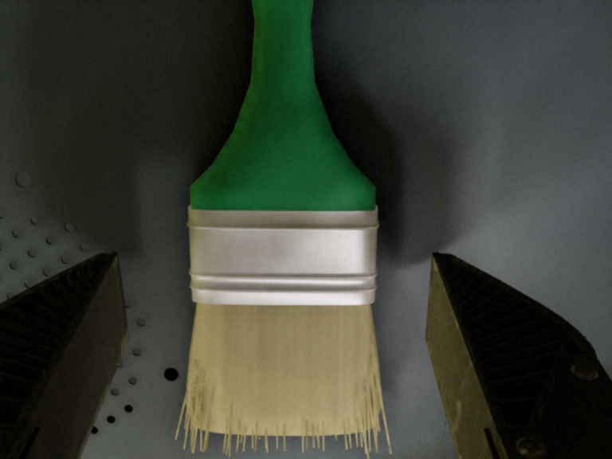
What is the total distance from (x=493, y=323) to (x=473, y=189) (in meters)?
0.062

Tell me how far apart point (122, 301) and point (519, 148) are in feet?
0.380

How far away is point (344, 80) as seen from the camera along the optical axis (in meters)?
0.178

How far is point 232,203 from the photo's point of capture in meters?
0.175

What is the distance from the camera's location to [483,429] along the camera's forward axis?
0.112 metres

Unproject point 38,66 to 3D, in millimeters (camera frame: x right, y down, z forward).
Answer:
(-73, -45, 178)

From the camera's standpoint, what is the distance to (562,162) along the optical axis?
0.184 m

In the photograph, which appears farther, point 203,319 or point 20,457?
point 203,319

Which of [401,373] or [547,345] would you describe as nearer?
[547,345]

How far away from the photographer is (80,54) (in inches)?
6.97

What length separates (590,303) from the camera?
7.68 inches

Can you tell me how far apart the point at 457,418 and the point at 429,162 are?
3.02 inches

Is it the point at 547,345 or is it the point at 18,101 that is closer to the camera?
the point at 547,345

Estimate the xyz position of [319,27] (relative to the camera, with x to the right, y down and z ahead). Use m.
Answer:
(0.004, -0.054, 0.175)

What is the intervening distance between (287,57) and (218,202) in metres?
0.042

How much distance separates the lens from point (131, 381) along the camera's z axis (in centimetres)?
32.6

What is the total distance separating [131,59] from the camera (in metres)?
0.177
